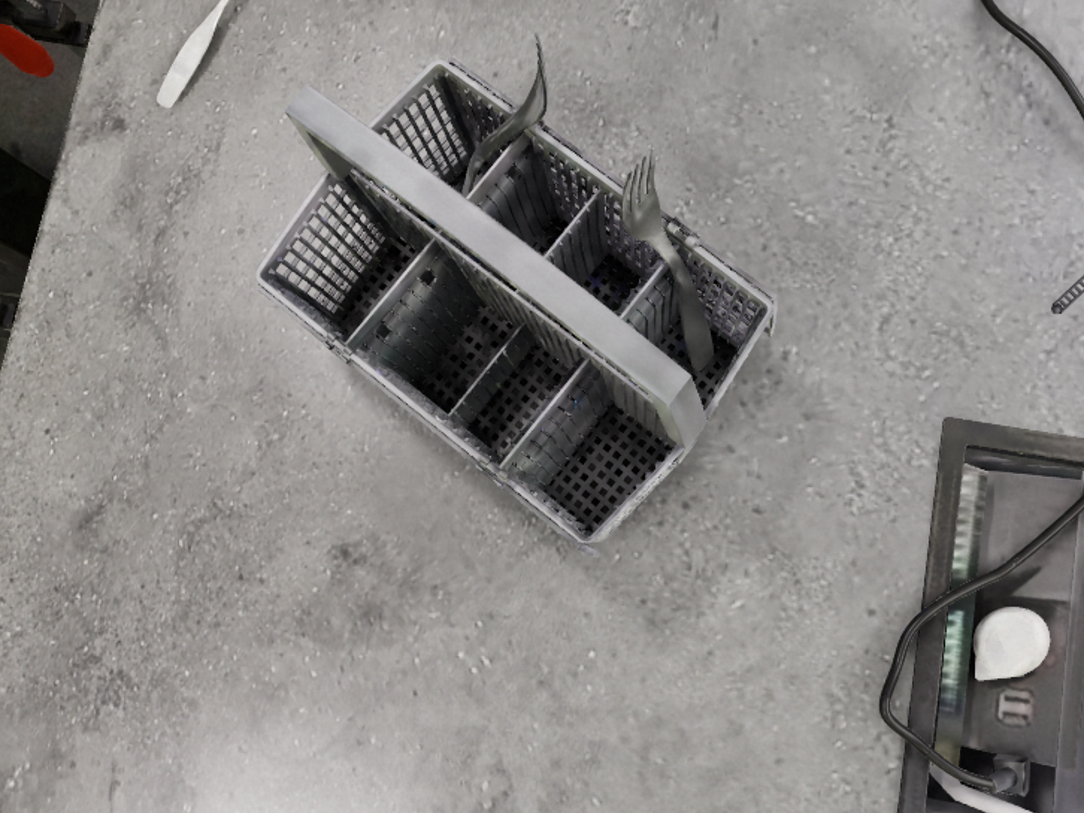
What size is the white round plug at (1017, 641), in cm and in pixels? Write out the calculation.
Actual size ≈ 4.0 cm
Edges: (973, 644), (1049, 640)
Apparent size = √((1049 - 973)² + (644 - 640)²) = 76 px
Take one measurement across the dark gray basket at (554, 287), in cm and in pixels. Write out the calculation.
Actual size ≈ 22.8 cm
Edges: (285, 113), (697, 437)
Apparent size = √((697 - 285)² + (437 - 113)²) = 524 px
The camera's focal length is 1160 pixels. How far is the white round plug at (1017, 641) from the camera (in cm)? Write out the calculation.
Depth = focal length × actual size / apparent size = 1160 × 4.0 / 76 = 61.1 cm
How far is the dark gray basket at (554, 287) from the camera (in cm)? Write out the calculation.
Depth = focal length × actual size / apparent size = 1160 × 22.8 / 524 = 50.5 cm
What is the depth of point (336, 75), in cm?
72.2
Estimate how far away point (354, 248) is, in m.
0.66
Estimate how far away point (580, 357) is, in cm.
58.7
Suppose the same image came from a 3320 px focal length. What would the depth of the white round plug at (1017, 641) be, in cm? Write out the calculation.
Depth = focal length × actual size / apparent size = 3320 × 4.0 / 76 = 174.7 cm
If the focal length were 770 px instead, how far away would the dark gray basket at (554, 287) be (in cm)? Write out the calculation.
Depth = focal length × actual size / apparent size = 770 × 22.8 / 524 = 33.5 cm
